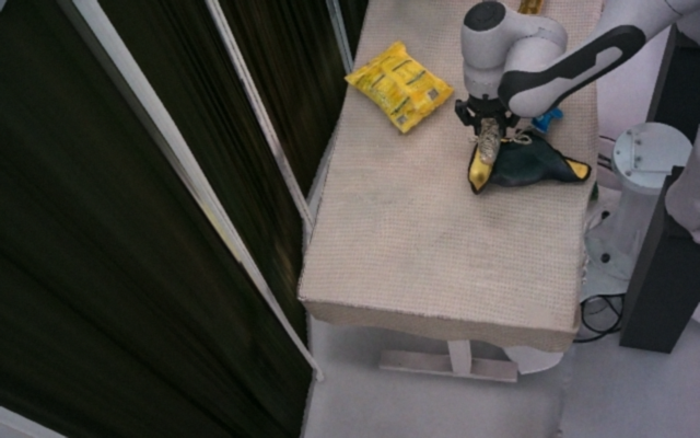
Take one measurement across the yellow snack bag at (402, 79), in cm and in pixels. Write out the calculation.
Physical size ~ 14.4 cm
Edge pixels: (379, 105), (418, 63)
Size in the image = sqrt((418 - 379)**2 + (105 - 63)**2) = 57 px
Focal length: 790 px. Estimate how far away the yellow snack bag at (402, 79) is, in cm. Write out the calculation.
Depth = focal length * physical size / size in the image = 790 * 14.4 / 57 = 199.6 cm
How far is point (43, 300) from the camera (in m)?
1.002
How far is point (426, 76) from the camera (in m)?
1.882
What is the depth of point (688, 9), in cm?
112.2
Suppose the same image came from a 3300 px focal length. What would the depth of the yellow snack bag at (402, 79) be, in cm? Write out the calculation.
Depth = focal length * physical size / size in the image = 3300 * 14.4 / 57 = 833.7 cm
